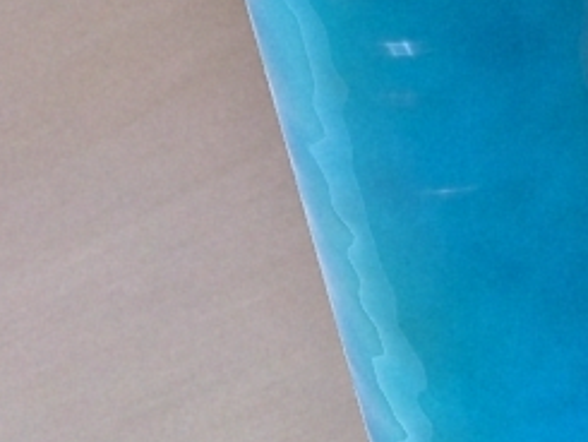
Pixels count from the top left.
**Question:** How far is the blue tube at column 483, row 222 from where the picture was taken?
**Answer:** Approx. 244 millimeters.

**Question:** Report the depth value at the spot at pixel column 320, row 224.
**Answer:** Approx. 260 millimeters.

**Question:** Give me the depth of the spot at pixel column 44, row 375.
**Answer:** Approx. 330 millimeters.

**Question:** the spot at pixel column 354, row 402 or the spot at pixel column 536, row 229 nearer to camera
**Answer:** The spot at pixel column 536, row 229.

